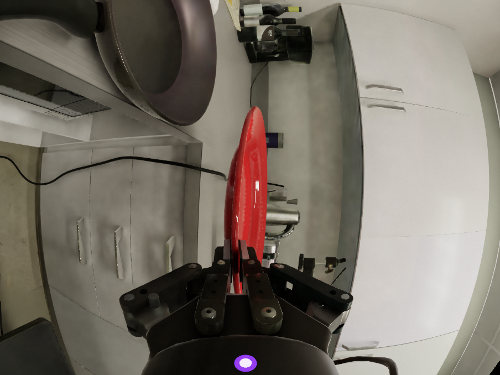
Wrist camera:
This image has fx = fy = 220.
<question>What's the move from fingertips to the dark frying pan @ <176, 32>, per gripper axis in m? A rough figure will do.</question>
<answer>left: 0.10; up: 0.30; forward: 0.21</answer>
